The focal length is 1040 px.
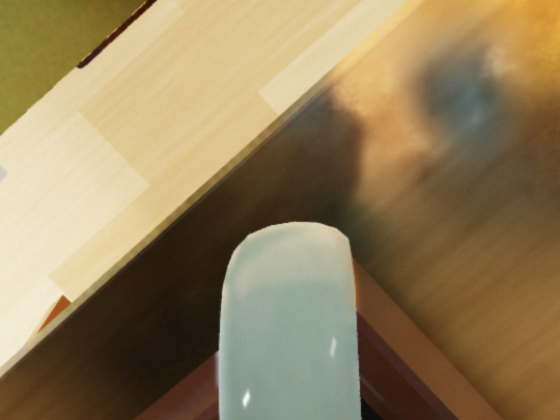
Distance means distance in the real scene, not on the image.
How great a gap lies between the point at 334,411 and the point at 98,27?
638mm

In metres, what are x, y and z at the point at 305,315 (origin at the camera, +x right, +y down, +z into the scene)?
(0.004, 0.015, 0.146)

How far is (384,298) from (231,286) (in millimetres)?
119

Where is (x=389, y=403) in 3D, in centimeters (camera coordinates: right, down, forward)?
(2.4, 4.3, 23.2)

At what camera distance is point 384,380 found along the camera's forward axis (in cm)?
23.0

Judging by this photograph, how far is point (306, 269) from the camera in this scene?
0.498 ft

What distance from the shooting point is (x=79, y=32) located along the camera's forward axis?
29.40 inches

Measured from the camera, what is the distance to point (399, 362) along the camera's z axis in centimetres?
23.0

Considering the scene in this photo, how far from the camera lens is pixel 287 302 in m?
0.15

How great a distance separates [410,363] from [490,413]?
52 mm

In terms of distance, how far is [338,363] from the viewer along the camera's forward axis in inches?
5.65

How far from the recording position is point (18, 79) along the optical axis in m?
0.76

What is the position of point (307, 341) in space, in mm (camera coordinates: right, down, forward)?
(4, 18, 144)

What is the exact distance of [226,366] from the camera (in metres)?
0.15

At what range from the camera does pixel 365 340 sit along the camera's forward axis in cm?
22.7
